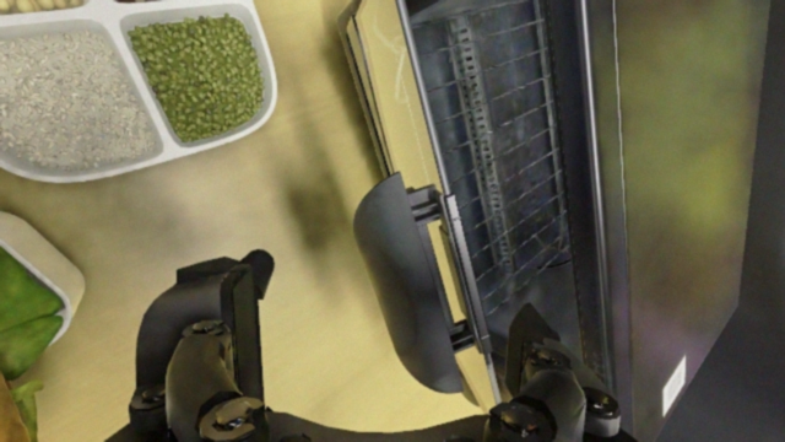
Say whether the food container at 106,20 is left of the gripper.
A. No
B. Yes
B

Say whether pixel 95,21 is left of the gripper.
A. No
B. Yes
B

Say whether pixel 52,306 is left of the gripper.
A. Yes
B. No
A

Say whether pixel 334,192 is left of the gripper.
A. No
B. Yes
B

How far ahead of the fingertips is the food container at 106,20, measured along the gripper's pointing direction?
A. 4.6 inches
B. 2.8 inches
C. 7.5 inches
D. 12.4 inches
B

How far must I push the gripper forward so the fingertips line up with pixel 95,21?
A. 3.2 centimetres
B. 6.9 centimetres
B

